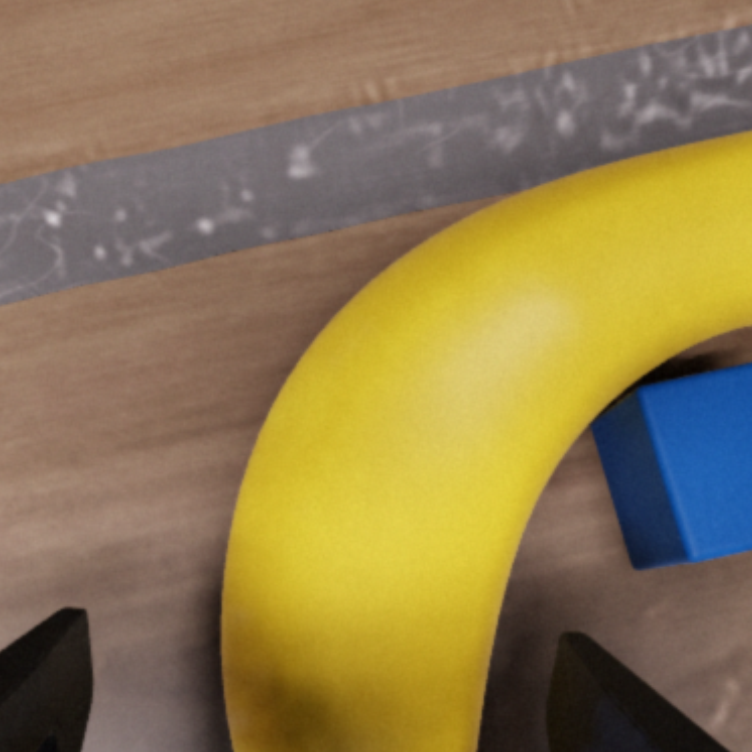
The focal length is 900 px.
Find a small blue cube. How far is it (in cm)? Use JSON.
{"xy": [702, 488], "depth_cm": 12.4}
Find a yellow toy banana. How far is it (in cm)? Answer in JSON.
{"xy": [617, 271], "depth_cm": 12.1}
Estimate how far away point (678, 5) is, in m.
0.173
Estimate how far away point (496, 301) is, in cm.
12.2
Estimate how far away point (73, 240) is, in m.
0.161
